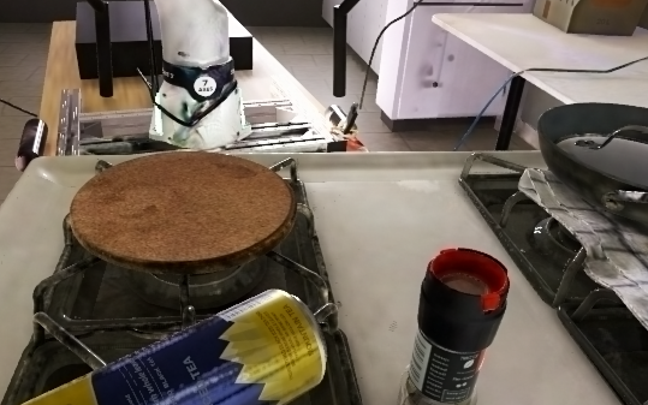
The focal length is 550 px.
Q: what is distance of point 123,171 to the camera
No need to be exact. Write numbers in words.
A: Forty-nine centimetres.
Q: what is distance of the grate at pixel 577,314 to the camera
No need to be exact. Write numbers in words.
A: Forty-two centimetres.
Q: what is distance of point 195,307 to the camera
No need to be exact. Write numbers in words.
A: Forty-four centimetres.
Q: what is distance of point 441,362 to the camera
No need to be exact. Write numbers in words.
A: Twenty-eight centimetres.
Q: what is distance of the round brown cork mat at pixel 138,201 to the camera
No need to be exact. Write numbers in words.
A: Forty-five centimetres.
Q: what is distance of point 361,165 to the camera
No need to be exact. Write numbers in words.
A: Sixty-three centimetres.
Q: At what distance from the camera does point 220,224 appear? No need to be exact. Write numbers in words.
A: Forty-three centimetres.
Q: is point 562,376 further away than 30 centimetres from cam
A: Yes.
